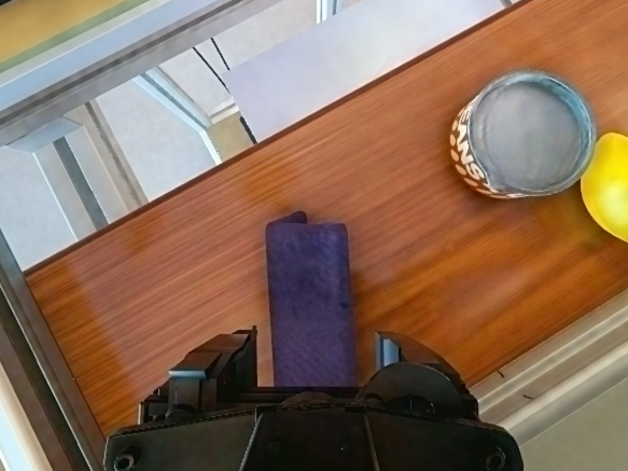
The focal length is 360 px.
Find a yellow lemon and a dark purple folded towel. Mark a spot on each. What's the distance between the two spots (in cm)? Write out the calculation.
Yellow lemon: at (612, 185), depth ≈ 17.9 cm
Dark purple folded towel: at (322, 290), depth ≈ 16.8 cm
Offset in the image plane ≈ 15.4 cm
Depth offset = 17.9 − 16.8 = 1.1 cm
Distance = √(offset in the image plane² + depth offset²) = √(15.4² + 1.1²) = 15.4 cm
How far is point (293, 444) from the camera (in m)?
0.074
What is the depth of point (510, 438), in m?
0.087
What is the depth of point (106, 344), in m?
0.198
